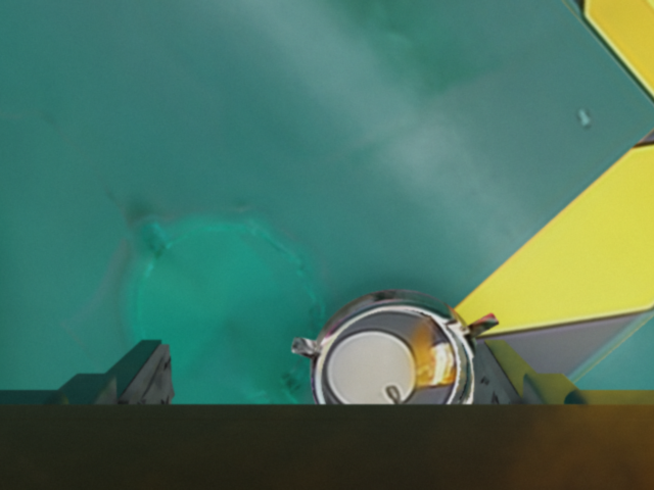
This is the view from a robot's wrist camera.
Next, the distance between the spot at 317,417 and the spot at 405,462. Report lengths in inches.
Answer: Approximately 0.7 inches.
From the camera's point of view, is the spot at 310,363 more than 20 inches away? True or false?
Answer: false
The spot at 20,469 is how far from the spot at 154,418 (inches)?
Answer: About 0.7 inches apart.
What's the range from the camera to the spot at 489,466 (inches)?
Answer: The spot at 489,466 sits about 3.6 inches away.
